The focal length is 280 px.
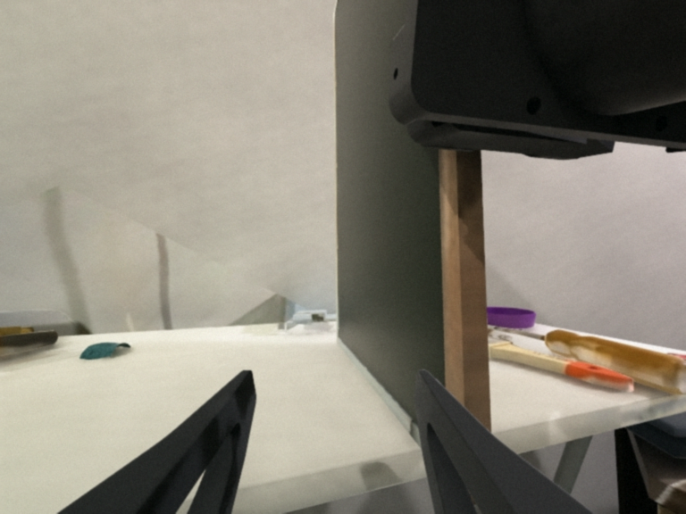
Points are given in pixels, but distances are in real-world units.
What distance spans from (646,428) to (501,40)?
1.483ft

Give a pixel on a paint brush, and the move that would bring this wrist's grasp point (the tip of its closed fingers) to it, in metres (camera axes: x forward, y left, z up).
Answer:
(609, 375), offset (0.116, -0.201, -0.045)

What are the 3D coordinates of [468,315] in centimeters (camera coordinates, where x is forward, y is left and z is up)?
(11.1, -4.9, -2.3)

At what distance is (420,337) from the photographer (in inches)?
5.71

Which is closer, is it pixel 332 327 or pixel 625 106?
pixel 625 106

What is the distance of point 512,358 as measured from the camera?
27.4 cm

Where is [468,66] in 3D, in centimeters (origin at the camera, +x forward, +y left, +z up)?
(6.1, -2.7, 4.1)

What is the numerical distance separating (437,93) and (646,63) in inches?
1.40

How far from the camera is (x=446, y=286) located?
0.120 m

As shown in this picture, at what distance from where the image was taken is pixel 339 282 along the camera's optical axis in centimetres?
34.1

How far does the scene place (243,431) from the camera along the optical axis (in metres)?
0.086

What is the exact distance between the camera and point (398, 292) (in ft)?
0.562

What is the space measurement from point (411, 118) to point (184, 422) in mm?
89

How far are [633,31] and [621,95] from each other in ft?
0.051

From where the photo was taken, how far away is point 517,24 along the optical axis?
6.1 centimetres

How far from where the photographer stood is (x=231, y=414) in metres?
0.077

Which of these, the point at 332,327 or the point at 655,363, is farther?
the point at 332,327

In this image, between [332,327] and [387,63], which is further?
[332,327]
